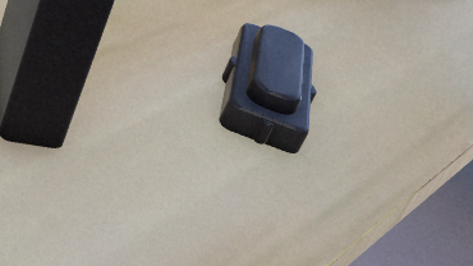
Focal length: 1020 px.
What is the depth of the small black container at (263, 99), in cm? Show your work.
True size ≈ 5.5 cm
Edges: (223, 71), (312, 98)
Apparent size = sqrt((312 - 223)^2 + (98 - 71)^2) = 93 px
Distance = focal length * true size / apparent size = 1020 * 5.5 / 93 = 60.3 cm
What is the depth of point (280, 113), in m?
0.574
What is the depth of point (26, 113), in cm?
49.9
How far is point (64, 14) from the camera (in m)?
0.467
